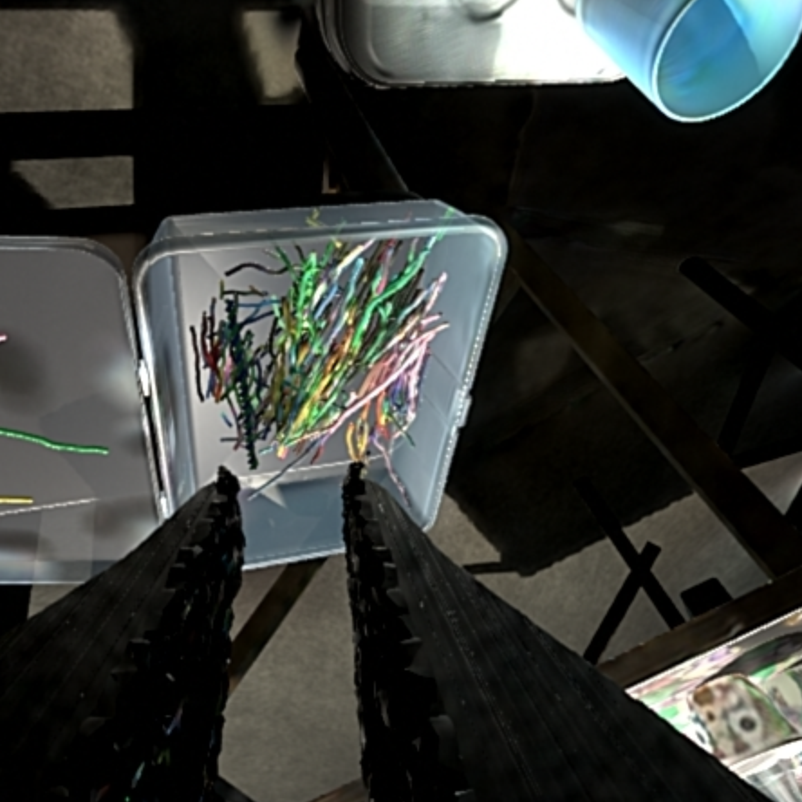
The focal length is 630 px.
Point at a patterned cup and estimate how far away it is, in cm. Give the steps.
Location: (716, 705)
Edges: (700, 686), (776, 762)
Span in pixels = √((776 - 700)² + (762 - 686)²) = 107 px
Physical span ≈ 7.7 cm
Depth = focal length × physical span / span in pixels = 630 × 7.7 / 107 = 45.3 cm
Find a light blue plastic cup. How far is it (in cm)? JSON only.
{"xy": [656, 24], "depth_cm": 28.4}
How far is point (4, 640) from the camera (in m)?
0.054
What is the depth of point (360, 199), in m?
0.382
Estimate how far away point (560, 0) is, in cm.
35.1
